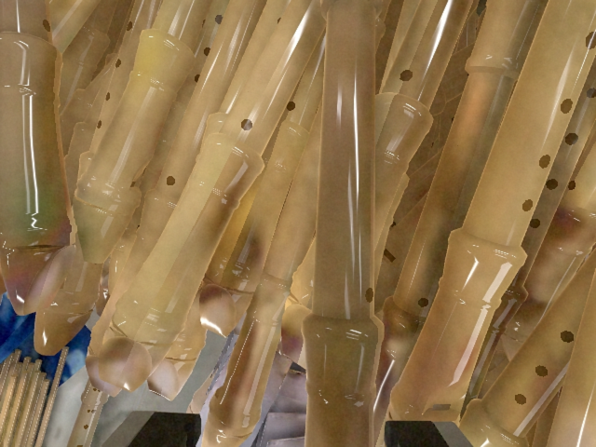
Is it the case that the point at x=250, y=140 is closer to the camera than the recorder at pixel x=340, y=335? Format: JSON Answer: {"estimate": false}
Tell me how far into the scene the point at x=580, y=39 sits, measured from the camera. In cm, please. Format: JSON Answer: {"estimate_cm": 12.3}
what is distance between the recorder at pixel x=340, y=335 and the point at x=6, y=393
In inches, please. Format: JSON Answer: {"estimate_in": 17.0}
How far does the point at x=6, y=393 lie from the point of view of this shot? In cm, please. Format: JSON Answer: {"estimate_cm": 37.5}
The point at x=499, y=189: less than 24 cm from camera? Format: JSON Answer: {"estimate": true}
